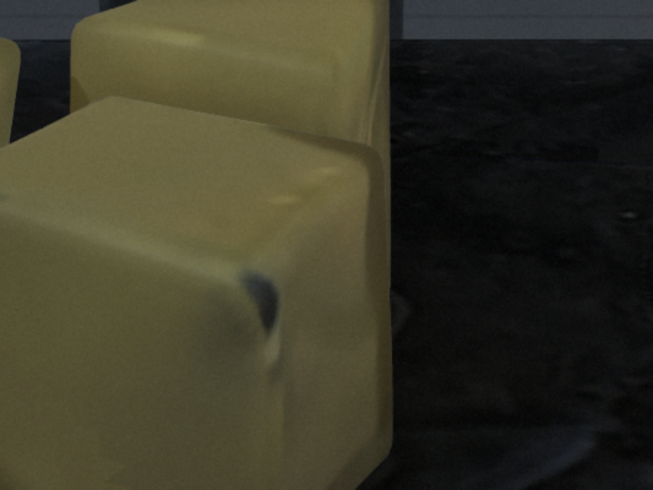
Q1. How much distance separates the camera from the point at (386, 469)?
A1. The distance from the camera to the point at (386, 469) comes out to 32.8 cm.

Q2. Please tell me the depth of the point at (55, 439) as seen from the camera.
A2. Along the camera's viewing axis, the point at (55, 439) is 29.3 cm out.

Q3. From the camera's point of view, which is nearer: the point at (86, 317) or the point at (542, 419)?
A3. When the point at (86, 317) and the point at (542, 419) are compared by distance to the camera, the closer is the point at (86, 317).

Q4. Let me check the distance from the point at (386, 469) to the point at (188, 55).
A4. The point at (386, 469) and the point at (188, 55) are 10.5 cm apart.

Q5. How do the point at (188, 55) and the point at (121, 184) compare, which is closer to the camera?
A5. Of the point at (188, 55) and the point at (121, 184), the lower depth value goes to the point at (121, 184).

Q6. Guess how far the point at (53, 469) is from the lens.
A6. The z-distance from the camera to the point at (53, 469) is 29.8 cm.

